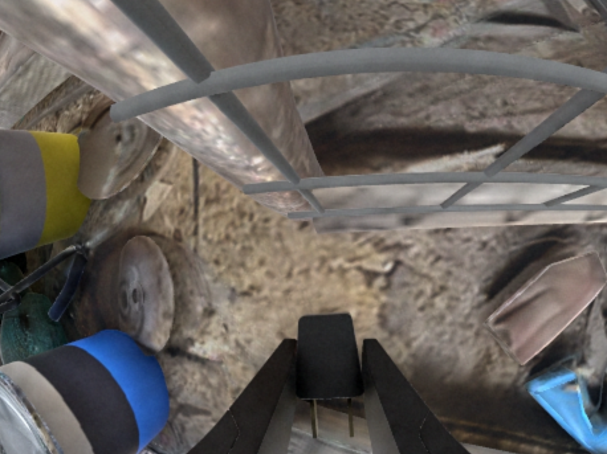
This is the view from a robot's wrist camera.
> The point at <346, 335> or the grey-brown disc at <139, 279>: which one is farther away from the camera?
The grey-brown disc at <139, 279>
> Checking: how far is the pinkish-brown scrap at <566, 289> from my camera right now?
14.3 centimetres
> What is the distance between the camera and the point at <86, 388>?
12.8 centimetres
> Quick one: depth of the point at <143, 348>?
19.2 centimetres
> Find the distance between the grey-brown disc at <139, 279> and the pinkish-brown scrap at <566, 289>.
28.5 centimetres
> Tell me the distance between the camera and the point at <541, 393>.
14.4 centimetres
> Is the separation between the point at <77, 352> and the camera under 33 centimetres?
Yes
> Need depth of the point at <29, 86> from the camera.
18.2 centimetres
